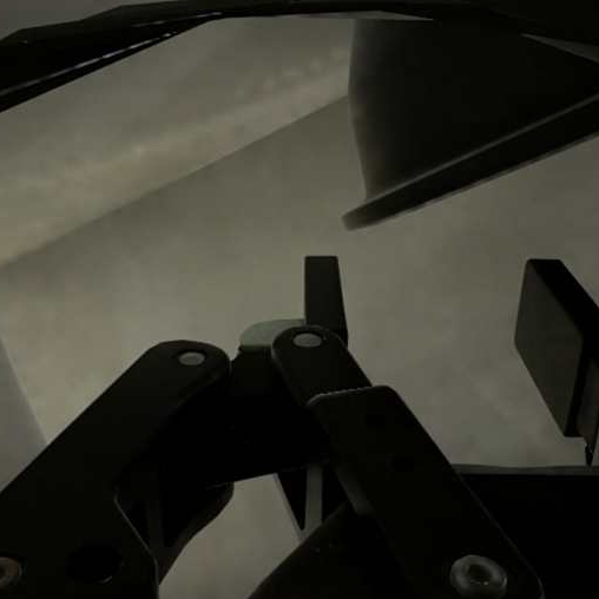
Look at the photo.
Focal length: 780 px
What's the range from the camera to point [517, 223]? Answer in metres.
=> about 0.333 m
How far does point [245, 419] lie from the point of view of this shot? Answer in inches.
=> about 4.8 in
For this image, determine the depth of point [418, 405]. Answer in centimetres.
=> about 36.4 cm
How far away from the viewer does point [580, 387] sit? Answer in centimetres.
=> about 13.8 cm
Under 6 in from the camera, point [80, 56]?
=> yep
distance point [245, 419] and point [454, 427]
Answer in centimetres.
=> about 25.6 cm
